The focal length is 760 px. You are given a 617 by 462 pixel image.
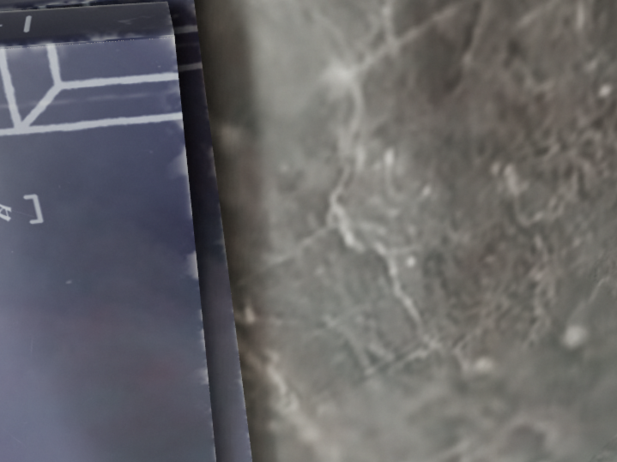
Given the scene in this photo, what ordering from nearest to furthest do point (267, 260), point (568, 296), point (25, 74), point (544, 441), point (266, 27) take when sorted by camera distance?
point (25, 74) → point (266, 27) → point (267, 260) → point (568, 296) → point (544, 441)

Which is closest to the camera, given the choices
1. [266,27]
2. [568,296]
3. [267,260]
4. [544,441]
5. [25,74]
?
[25,74]

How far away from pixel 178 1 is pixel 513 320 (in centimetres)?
9.6

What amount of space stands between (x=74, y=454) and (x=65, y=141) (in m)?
0.053

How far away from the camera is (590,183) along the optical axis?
0.139 meters

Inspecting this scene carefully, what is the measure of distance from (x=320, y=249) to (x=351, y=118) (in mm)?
25

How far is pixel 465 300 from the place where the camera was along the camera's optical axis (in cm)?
14.8

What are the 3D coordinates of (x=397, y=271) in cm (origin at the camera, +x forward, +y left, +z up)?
(14.0, -1.6, -0.7)

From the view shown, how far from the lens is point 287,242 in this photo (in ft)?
0.426

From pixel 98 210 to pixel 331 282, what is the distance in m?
0.055

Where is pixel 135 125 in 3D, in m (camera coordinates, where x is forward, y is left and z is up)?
(0.086, 0.019, 0.012)

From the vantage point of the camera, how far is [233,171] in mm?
120

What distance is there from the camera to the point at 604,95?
0.129 m

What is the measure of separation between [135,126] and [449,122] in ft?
0.188

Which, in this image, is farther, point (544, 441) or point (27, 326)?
point (544, 441)

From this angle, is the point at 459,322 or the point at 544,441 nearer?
the point at 459,322

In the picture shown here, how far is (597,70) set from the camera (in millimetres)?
126

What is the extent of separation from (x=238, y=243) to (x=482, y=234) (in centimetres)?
4.5

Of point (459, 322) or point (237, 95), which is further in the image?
point (459, 322)

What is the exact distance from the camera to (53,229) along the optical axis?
0.301ft

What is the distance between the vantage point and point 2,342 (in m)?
0.100

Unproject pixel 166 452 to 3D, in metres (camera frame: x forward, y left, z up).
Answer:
(0.119, 0.022, -0.034)

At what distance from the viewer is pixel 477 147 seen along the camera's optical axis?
0.129 meters
